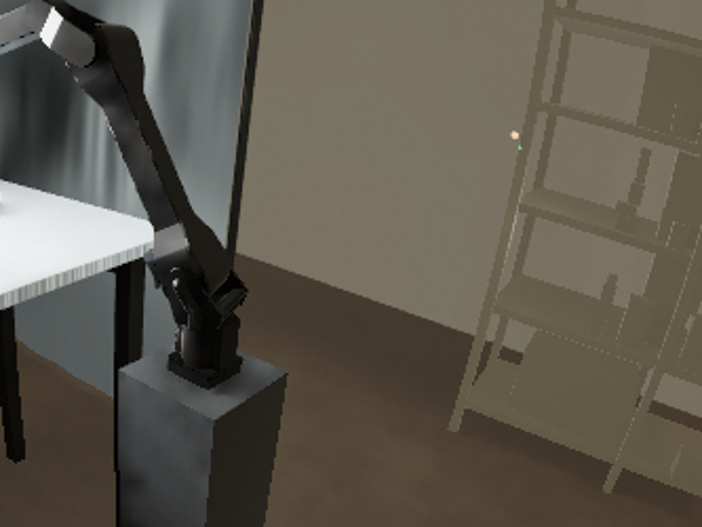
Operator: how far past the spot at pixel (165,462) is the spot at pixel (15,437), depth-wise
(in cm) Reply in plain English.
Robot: About 77 cm.
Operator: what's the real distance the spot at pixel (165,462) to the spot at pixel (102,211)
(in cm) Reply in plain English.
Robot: ~68 cm
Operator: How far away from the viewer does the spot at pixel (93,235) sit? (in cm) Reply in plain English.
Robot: I'd say 106 cm.
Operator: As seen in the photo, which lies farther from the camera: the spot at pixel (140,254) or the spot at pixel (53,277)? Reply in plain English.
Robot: The spot at pixel (140,254) is further.
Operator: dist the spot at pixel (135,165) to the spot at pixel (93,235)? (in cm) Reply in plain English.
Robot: Straight line: 50 cm.
